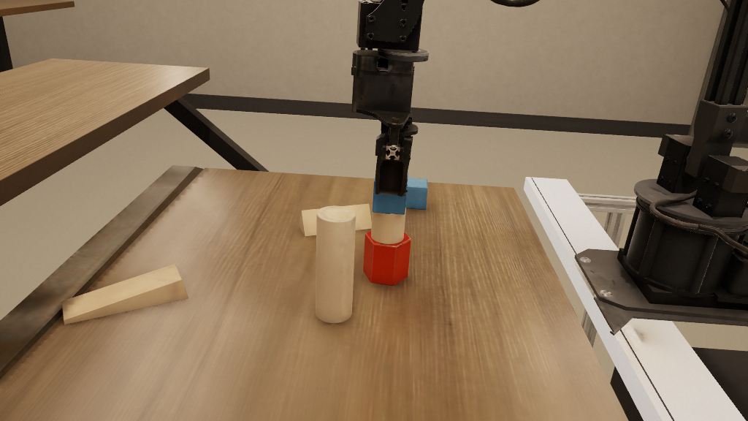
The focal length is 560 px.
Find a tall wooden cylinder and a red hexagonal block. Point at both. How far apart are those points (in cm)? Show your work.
Tall wooden cylinder: pixel (335, 229), depth ≈ 41.3 cm
Red hexagonal block: pixel (391, 257), depth ≈ 49.3 cm
Difference in the image plane ≈ 5.2 cm
Depth difference = 49.3 - 41.3 = 8.0 cm
Total distance = √(difference in the image plane² + depth difference²) = √(5.2² + 8.0²) = 9.5 cm
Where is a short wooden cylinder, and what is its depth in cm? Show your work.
Position in the image: (380, 221)
Edges: (371, 225), (404, 225)
Apparent size = 404 - 371 = 33 px
Actual size ≈ 2.8 cm
Depth = focal length × actual size / apparent size = 560 × 2.8 / 33 = 47.5 cm
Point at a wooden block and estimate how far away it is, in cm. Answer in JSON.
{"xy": [98, 305], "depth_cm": 44.0}
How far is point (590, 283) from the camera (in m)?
0.545
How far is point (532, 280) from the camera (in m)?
0.528
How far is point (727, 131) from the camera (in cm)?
47.6
